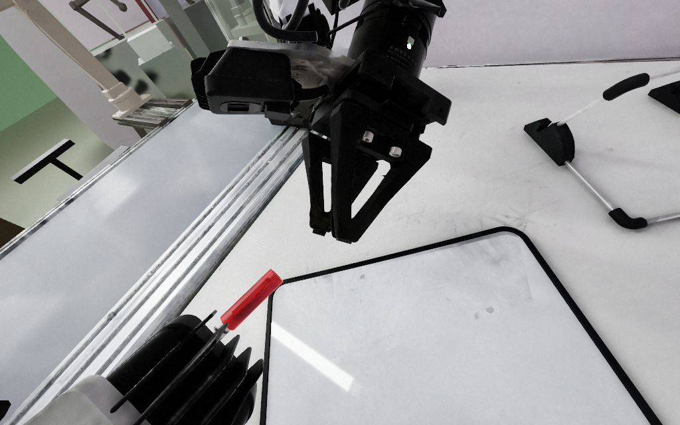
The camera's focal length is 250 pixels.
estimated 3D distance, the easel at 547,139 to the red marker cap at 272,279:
35.9 centimeters
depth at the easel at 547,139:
30.7 centimeters
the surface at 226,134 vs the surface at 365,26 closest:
the surface at 365,26
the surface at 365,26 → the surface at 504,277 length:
25.2 centimeters
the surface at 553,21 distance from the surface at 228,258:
64.2 centimeters
